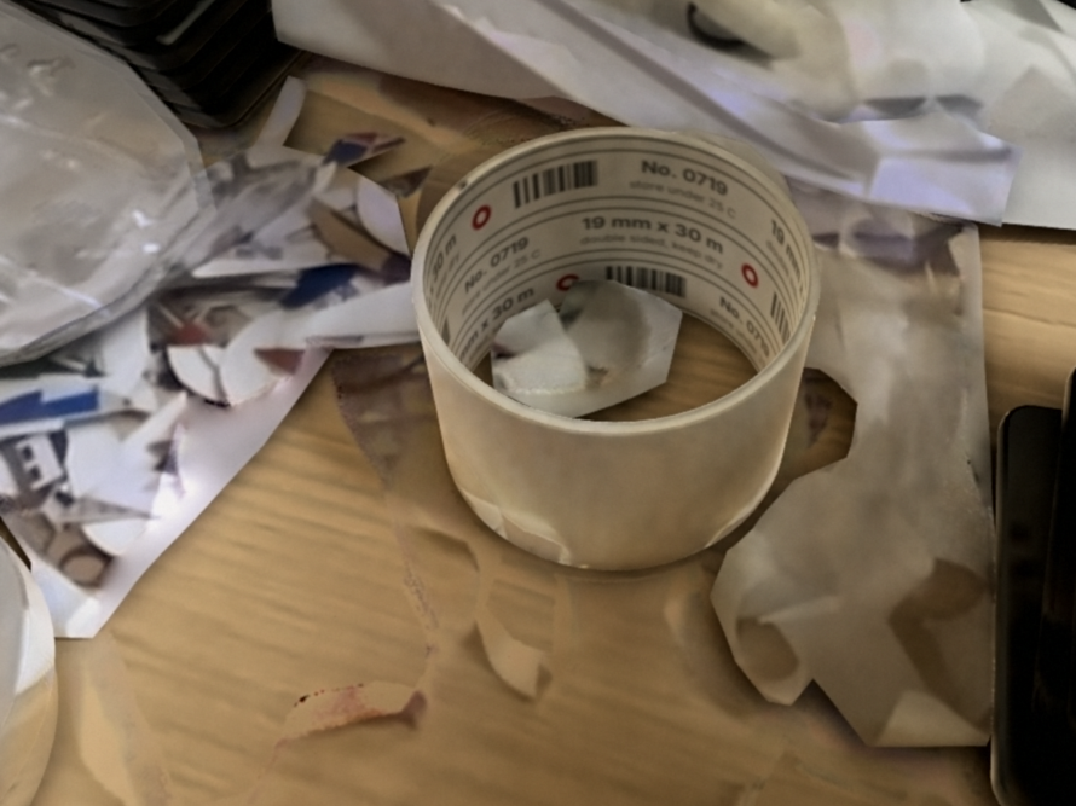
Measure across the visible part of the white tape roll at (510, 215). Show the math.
True size ≈ 10.3 cm
Edges: (582, 129), (676, 560)
Size in the image = √((676 − 582)² + (560 − 129)²) = 441 px
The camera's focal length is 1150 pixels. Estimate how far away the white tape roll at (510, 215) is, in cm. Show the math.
Distance from the camera = focal length × true size ÷ size in the image = 1150 × 10.3 ÷ 441 = 26.9 cm
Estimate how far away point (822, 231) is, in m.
0.316
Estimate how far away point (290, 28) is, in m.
0.354
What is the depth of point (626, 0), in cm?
36.4
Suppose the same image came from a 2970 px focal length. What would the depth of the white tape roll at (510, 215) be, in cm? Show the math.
Distance from the camera = focal length × true size ÷ size in the image = 2970 × 10.3 ÷ 441 = 69.4 cm
